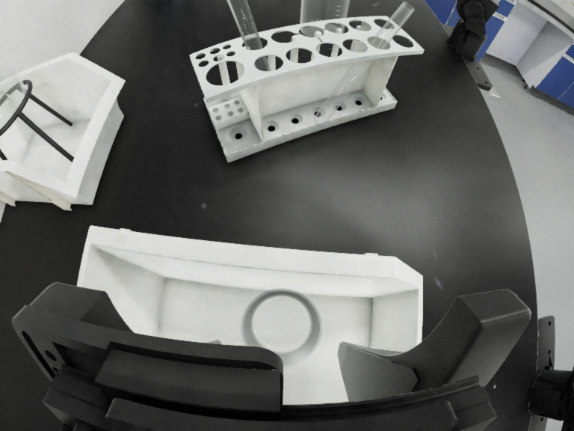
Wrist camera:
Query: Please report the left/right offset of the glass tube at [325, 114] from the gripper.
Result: 4.5cm right.
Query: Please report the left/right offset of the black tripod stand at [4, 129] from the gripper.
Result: 26.1cm left.
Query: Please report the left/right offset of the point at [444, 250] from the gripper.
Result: 16.7cm right.
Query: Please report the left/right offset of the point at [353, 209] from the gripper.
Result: 7.1cm right.
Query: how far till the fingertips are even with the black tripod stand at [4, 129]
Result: 6.2cm.
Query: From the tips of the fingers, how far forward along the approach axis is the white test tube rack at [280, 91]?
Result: 17.7cm.
